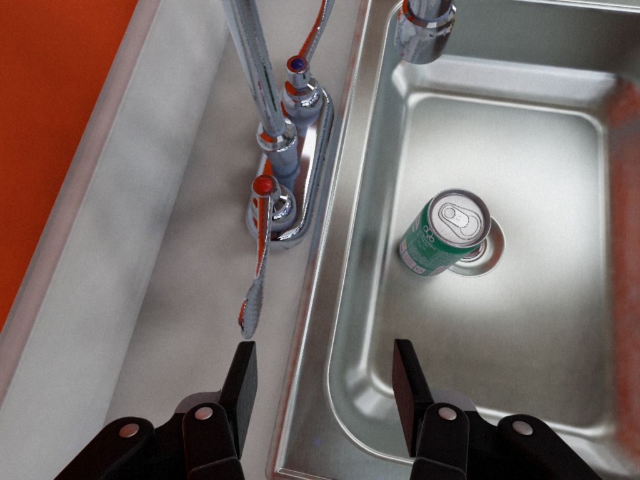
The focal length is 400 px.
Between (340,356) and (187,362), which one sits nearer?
(187,362)

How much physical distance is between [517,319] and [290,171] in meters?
0.275

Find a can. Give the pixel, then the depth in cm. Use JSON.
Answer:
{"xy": [456, 231], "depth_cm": 33.3}

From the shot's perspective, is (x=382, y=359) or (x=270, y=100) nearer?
(x=270, y=100)

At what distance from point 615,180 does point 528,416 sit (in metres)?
0.437

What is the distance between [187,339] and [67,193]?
136 mm

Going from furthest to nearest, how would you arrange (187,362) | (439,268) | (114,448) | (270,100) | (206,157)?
1. (439,268)
2. (206,157)
3. (187,362)
4. (270,100)
5. (114,448)

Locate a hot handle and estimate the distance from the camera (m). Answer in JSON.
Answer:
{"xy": [269, 203], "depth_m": 0.270}

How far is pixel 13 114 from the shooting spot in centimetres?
20.0

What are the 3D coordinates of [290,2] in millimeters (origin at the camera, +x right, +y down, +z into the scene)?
(-30, -241, 404)

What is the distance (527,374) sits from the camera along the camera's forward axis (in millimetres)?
387

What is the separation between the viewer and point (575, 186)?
1.450ft

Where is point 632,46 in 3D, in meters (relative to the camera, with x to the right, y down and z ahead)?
(0.325, -0.202, 0.414)

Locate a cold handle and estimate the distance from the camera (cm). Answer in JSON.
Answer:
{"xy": [297, 86], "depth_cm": 31.5}

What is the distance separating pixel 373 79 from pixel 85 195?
263 mm

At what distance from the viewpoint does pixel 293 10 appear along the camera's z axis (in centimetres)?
40.1

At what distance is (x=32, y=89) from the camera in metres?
0.208

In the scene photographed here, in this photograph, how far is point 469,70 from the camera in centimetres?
47.3

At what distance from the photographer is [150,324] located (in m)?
0.315

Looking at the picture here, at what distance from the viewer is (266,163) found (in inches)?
12.93
